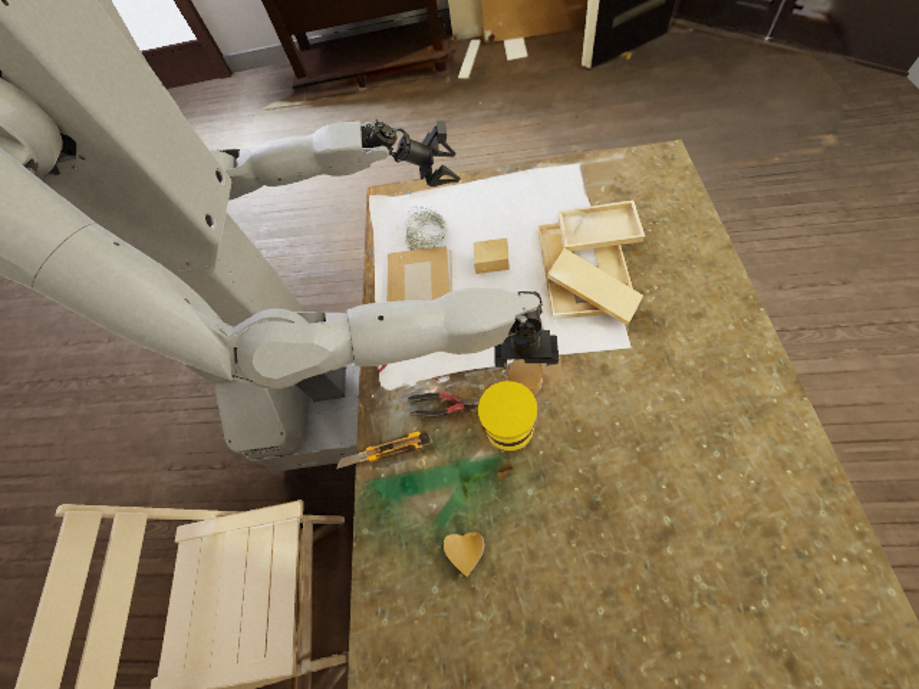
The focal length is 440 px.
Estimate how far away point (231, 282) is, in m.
0.978
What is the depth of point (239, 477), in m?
1.807
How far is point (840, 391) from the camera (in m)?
1.649
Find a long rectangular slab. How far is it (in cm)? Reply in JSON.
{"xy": [606, 286], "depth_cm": 107.1}
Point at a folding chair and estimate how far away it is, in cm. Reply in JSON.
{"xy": [256, 609], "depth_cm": 115.5}
